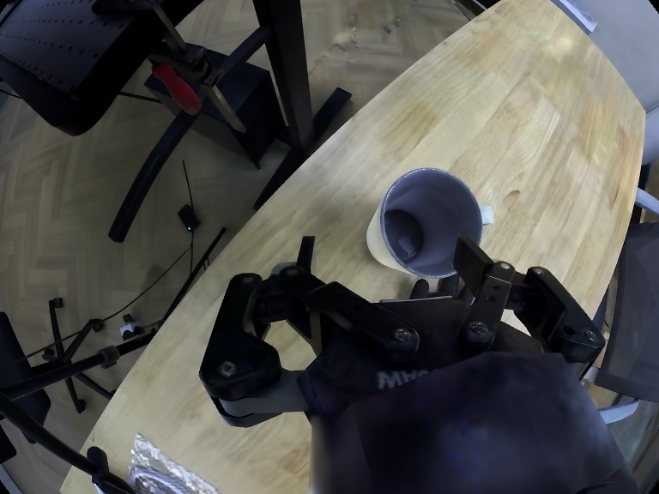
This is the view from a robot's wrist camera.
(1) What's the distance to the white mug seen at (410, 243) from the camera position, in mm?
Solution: Approximately 312 mm.
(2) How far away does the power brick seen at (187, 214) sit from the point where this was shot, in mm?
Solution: Approximately 972 mm.
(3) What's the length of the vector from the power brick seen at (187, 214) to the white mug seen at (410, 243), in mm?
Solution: Approximately 928 mm.
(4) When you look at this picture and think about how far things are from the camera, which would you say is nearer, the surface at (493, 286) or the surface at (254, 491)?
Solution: The surface at (493, 286).
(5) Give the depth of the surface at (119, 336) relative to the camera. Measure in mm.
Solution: Approximately 964 mm.
